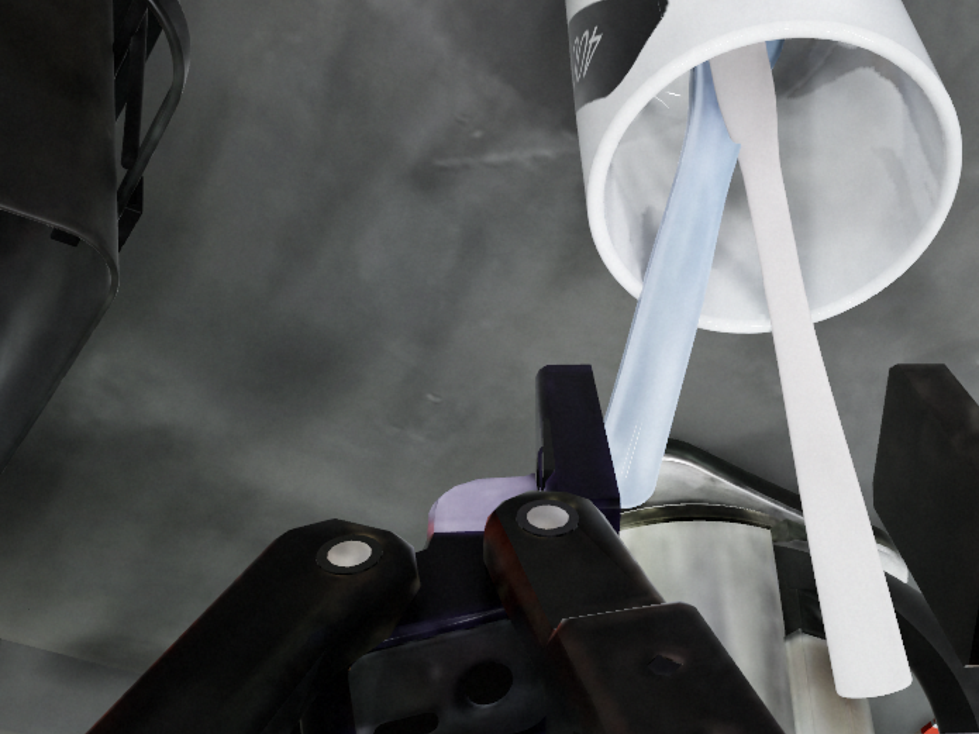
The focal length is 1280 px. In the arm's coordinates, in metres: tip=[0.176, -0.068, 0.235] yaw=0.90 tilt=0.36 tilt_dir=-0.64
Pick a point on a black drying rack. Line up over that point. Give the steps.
Black drying rack: pixel (169, 11)
Where the gripper would land: above the picture
Offset right in the picture ≈ -0.090 m
Offset up in the picture ≈ 0.001 m
Picture right, in the arm's axes = (cos(yaw), sin(yaw)) = (cos(0.90), sin(0.90)) = (0.622, 0.783)
Picture up, in the arm's axes = (-sin(yaw), cos(yaw)) = (-0.783, 0.622)
Move = offset right × picture right + offset up × picture up = -0.090 × (0.622, 0.783) + 0.001 × (-0.783, 0.622) = (-0.057, -0.070) m
Target = tip + move = (0.176, -0.068) + (-0.057, -0.070) = (0.119, -0.138) m
Distance to move = √((-0.057)² + (-0.070)²) = 0.090 m
Lined up before moving (within 0.02 m)? 0.090 ≥ 0.02, so no
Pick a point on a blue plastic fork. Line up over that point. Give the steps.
Blue plastic fork: pixel (697, 199)
Where the gripper would land: above the picture
Offset right in the picture ≈ 0.024 m
Offset up in the picture ≈ -0.073 m
Picture right, in the arm's axes = (cos(yaw), sin(yaw)) = (cos(0.90), sin(0.90)) = (0.622, 0.783)
Picture up, in the arm's axes = (-sin(yaw), cos(yaw)) = (-0.783, 0.622)
Move = offset right × picture right + offset up × picture up = 0.024 × (0.622, 0.783) + (-0.073) × (-0.783, 0.622) = (0.072, -0.027) m
Target = tip + move = (0.176, -0.068) + (0.072, -0.027) = (0.248, -0.095) m
Distance to move = √(0.072² + (-0.027)²) = 0.077 m
Lined up before moving (within 0.02 m)? 0.077 ≥ 0.02, so no
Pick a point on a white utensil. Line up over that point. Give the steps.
White utensil: pixel (838, 572)
Where the gripper would land: above the picture
Offset right in the picture ≈ 0.056 m
Offset up in the picture ≈ -0.130 m
Picture right, in the arm's axes = (cos(yaw), sin(yaw)) = (cos(0.90), sin(0.90)) = (0.622, 0.783)
Picture up, in the arm's axes = (-sin(yaw), cos(yaw)) = (-0.783, 0.622)
Move = offset right × picture right + offset up × picture up = 0.056 × (0.622, 0.783) + (-0.130) × (-0.783, 0.622) = (0.137, -0.037) m
Target = tip + move = (0.176, -0.068) + (0.137, -0.037) = (0.313, -0.105) m
Distance to move = √(0.137² + (-0.037)²) = 0.142 m
Lined up before moving (within 0.02 m)? 0.142 ≥ 0.02, so no
